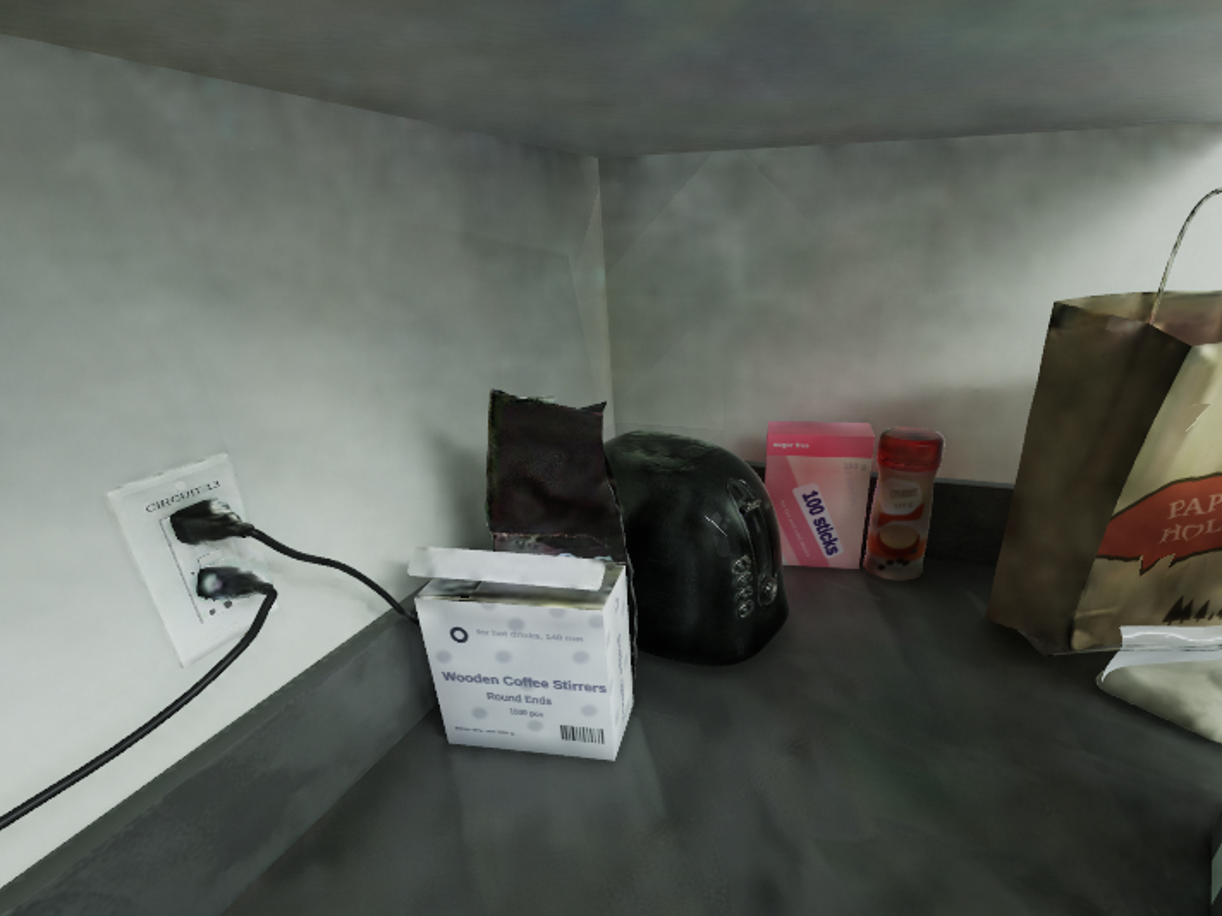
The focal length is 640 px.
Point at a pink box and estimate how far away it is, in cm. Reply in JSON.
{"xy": [824, 456], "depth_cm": 73.2}
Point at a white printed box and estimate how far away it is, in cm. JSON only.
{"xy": [488, 610], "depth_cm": 46.3}
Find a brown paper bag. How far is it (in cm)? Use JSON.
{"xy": [1130, 480], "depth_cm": 47.3}
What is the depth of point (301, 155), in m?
0.41
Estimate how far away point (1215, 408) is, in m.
0.44
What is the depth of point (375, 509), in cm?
50.4
